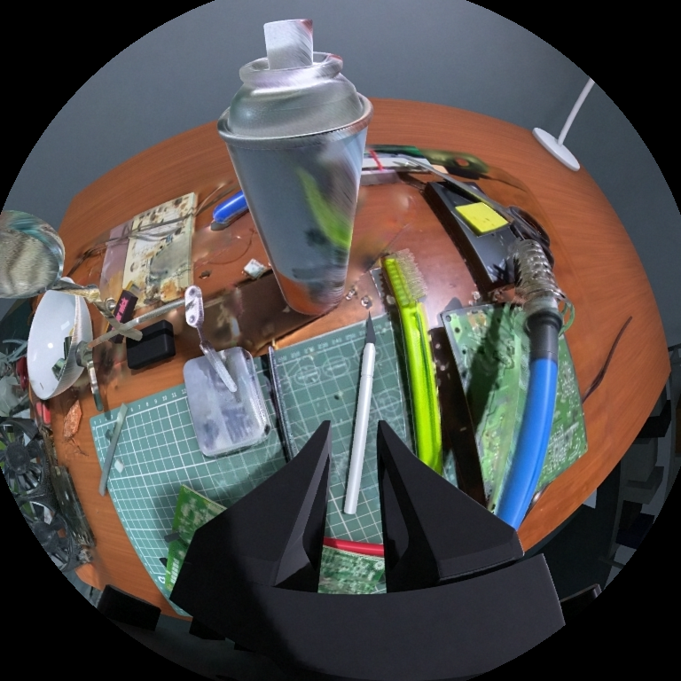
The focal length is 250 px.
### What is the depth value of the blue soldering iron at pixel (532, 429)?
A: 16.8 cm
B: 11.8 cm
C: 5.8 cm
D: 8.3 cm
D

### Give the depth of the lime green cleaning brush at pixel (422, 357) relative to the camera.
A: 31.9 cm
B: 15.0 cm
B

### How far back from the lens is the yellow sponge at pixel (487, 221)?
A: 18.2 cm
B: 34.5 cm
A

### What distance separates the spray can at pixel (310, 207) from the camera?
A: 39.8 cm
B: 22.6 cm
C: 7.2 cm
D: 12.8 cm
C

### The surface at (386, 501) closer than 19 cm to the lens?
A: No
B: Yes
B

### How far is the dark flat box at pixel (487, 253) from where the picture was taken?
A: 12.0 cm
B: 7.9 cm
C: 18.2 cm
C

